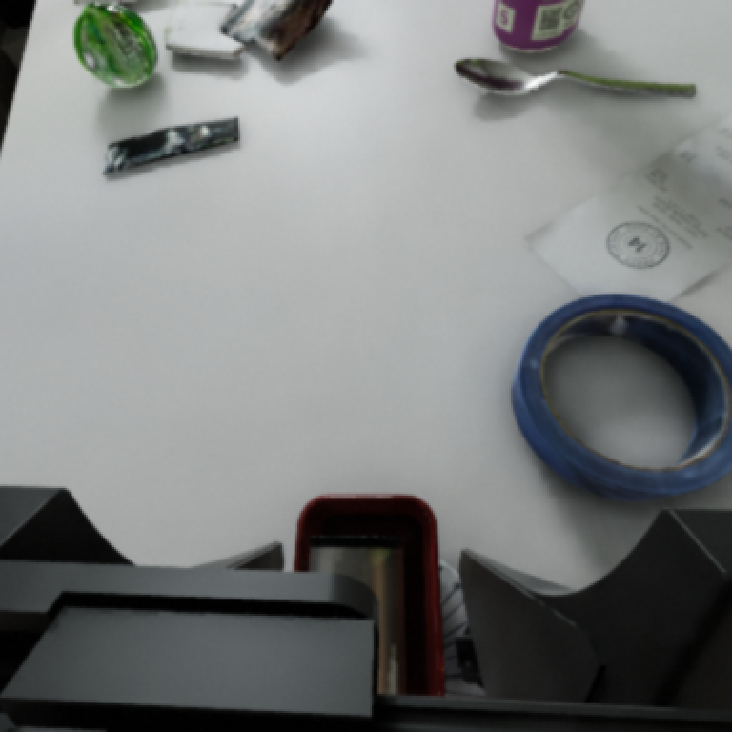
Input: how far left or right do the fingers have to go to be in line with pixel <616, 12>
Reply in plain English.
Output: The lateral shift required before the jaws line up with pixel <616, 12> is 18.3 cm right.
Input: In image space from the wrist cam, does the gripper go up or down toward the small spoon near <481, 73>? Reply in plain English.
Output: To face the small spoon near <481, 73> head-on, the arm should shift in its camera frame up.
Input: What's the along-axis gap between the gripper tips and the receipt? Reply in plain English.
Output: Only counting the approach direction, the receipt is forward of the fingertip plane by 15.0 cm.
Input: To center the gripper's aim on the flat strip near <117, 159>, which vertical direction in the camera picture? Reply in plain English.
Output: Per the wrist feed, pointing the jaws at the flat strip needs a move up.
Input: Right or left: which way to slide the gripper toward the small spoon near <481, 73>? Reply in plain English.
Output: To grasp the small spoon near <481, 73>, the jaws have to slide right.
Input: left or right of the gripper, pixel <107, 39>? Reply in plain English.
Output: To reach pixel <107, 39>, the hand has to go left.
Input: What left/right and up/down correction puts the green ball near <128, 63> dead ahead of the jaws? Reply in plain English.
Output: You point straight at the green ball near <128, 63> after moving 21.1 cm left and 20.0 cm up.
